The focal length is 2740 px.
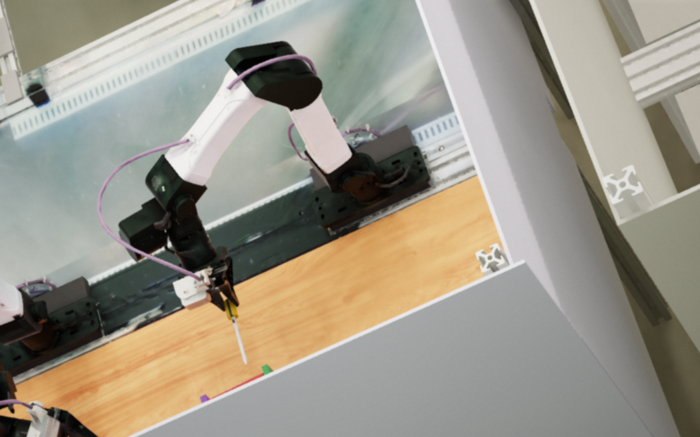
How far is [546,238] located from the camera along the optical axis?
3.676 metres

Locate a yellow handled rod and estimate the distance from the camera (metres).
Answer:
(230,311), 4.348 metres

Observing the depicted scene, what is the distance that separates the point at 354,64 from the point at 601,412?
120.4 cm

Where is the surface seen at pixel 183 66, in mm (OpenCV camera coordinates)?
(-291, -266, 4785)

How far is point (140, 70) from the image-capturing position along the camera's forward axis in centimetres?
481.7

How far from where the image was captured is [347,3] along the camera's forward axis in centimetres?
471.5

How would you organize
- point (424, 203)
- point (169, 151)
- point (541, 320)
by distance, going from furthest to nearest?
point (424, 203) > point (169, 151) > point (541, 320)

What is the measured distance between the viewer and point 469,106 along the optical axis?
351.3 centimetres

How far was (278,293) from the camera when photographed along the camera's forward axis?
4500mm

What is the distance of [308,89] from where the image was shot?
4164 millimetres

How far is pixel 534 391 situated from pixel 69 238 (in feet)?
4.602

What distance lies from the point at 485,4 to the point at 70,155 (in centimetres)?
93.2

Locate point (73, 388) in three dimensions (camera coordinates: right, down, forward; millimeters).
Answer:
(-462, 284, 4566)

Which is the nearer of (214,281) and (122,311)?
(214,281)

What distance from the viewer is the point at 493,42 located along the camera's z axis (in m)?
4.100

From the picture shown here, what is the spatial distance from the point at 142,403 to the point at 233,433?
1.114 metres

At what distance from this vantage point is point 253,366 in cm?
445.4

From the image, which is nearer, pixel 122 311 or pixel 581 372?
pixel 581 372
